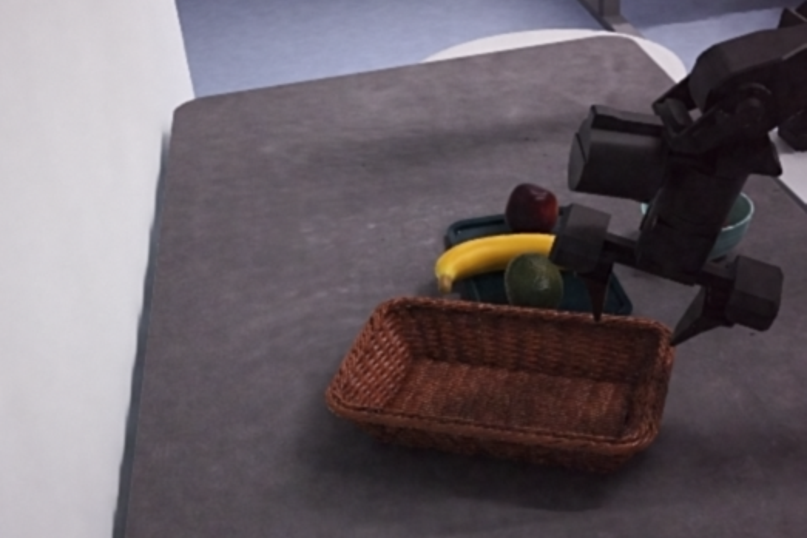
> How long is it, the brown wicker basket? Tell me briefly.
The estimate for the length of the brown wicker basket is 0.30 m.
> How far back from the lens is the dark plum? Tell me briefly.
From where the picture was taken, the dark plum is about 1.30 m away.
